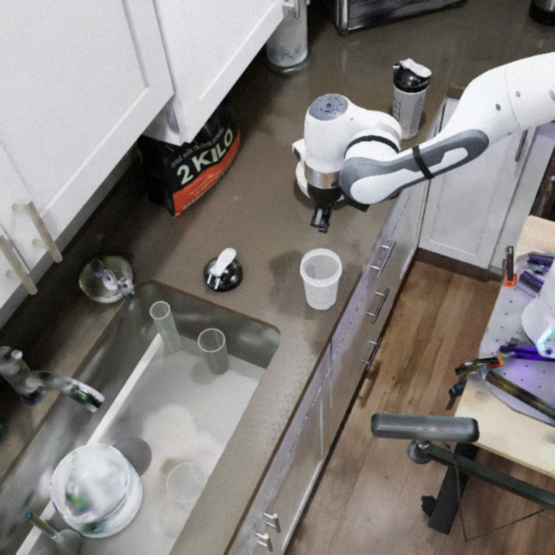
- Checking: how far is the utensil seen at column 70, row 541 from the dish seen at column 105, row 473, in metres? Answer in a sentence.
- They're about 0.16 metres apart.
- At what distance from the camera does the utensil seen at column 70, row 541 appear, in metres? Tell me briefly.
- Roughly 1.50 metres from the viewpoint.
- Need depth of the cup seen at column 323, row 272 from the camera. I need it in metres. Tell me briefly.
- Maybe 1.58 metres.
- the point at column 373, row 321 or the point at column 68, row 434 nearer to camera
Tell me briefly.
- Looks like the point at column 68, row 434.
